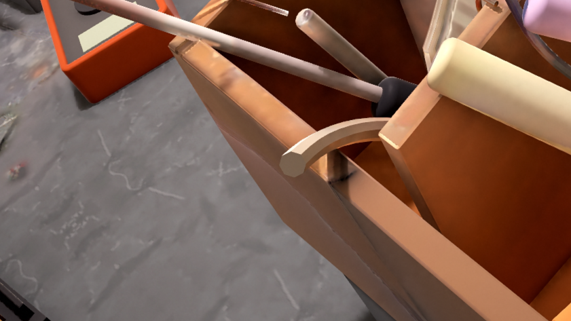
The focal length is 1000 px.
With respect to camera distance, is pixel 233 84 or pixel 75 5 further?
pixel 75 5

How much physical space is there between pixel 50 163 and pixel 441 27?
1.121 ft

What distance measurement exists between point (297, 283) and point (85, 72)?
0.708 feet

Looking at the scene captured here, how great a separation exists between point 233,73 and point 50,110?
0.35 meters

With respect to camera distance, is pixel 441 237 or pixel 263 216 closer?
pixel 441 237

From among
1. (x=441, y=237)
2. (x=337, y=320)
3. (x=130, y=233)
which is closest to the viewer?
(x=441, y=237)

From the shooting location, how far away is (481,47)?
0.840 feet

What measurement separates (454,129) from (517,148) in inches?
1.20

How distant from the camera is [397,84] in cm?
33.5

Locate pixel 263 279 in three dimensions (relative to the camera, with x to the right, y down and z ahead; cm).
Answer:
(-1.0, 5.6, 46.5)

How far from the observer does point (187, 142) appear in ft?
1.81

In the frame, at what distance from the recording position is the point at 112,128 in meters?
0.59

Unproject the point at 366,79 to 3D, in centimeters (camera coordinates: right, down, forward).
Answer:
(2.8, -2.8, 34.4)

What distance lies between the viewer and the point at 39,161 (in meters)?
0.60

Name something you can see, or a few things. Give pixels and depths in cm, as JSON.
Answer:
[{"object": "long thin metallic rod", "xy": [398, 89], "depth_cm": 33.4}, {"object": "curved beige rod", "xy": [291, 163], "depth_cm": 23.4}]

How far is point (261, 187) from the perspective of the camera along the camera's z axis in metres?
0.38

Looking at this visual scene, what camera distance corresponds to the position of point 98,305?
1.645 feet

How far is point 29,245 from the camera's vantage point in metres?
0.55
